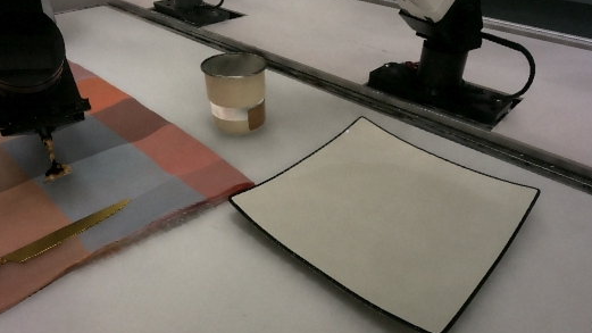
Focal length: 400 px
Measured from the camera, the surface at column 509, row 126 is 518 mm away.
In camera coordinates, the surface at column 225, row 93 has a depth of 475 mm.
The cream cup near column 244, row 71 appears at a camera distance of 533 mm.
